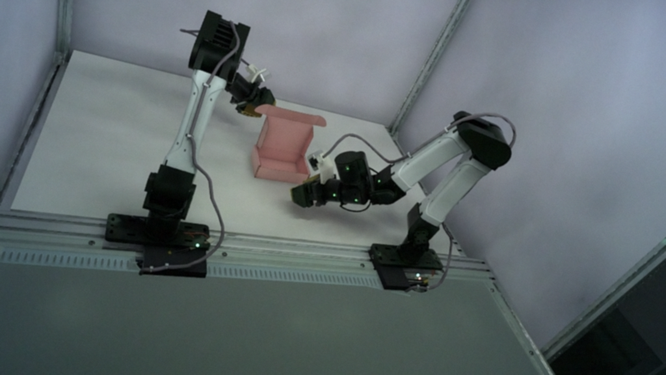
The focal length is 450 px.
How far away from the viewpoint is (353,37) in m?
1.611

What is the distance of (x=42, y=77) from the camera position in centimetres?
124.5

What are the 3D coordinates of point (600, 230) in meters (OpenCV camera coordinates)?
(0.623, 0.101, 1.058)

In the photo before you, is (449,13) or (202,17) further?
(449,13)

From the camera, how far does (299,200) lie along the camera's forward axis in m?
1.120

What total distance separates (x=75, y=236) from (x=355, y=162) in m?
0.585

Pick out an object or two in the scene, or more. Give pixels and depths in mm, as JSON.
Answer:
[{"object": "pink cardboard box", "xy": [286, 130], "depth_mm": 1280}]

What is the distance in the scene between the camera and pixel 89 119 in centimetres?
115.3

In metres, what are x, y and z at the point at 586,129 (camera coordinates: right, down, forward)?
(0.629, -0.144, 1.128)

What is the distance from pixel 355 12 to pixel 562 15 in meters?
0.646

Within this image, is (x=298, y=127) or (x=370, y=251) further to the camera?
(x=298, y=127)

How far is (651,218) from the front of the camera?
96.3 centimetres

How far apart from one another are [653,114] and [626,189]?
172 millimetres

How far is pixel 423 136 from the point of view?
5.690 ft

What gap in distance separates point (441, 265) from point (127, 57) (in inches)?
45.93

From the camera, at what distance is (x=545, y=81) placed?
4.137 ft

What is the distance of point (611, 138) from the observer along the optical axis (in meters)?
1.067

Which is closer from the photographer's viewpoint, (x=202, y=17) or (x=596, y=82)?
(x=596, y=82)
